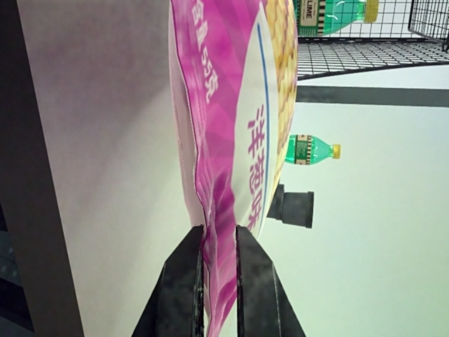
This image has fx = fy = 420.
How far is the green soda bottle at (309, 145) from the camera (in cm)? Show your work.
Actual size ≈ 6.0 cm
Edge pixels: (308, 165), (310, 135)
Apparent size = √((310 − 308)² + (165 − 135)²) = 30 px
Depth = focal length × actual size / apparent size = 420 × 6.0 / 30 = 84.0 cm
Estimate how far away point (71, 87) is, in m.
0.158
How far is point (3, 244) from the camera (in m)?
1.237
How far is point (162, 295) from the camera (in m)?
0.086
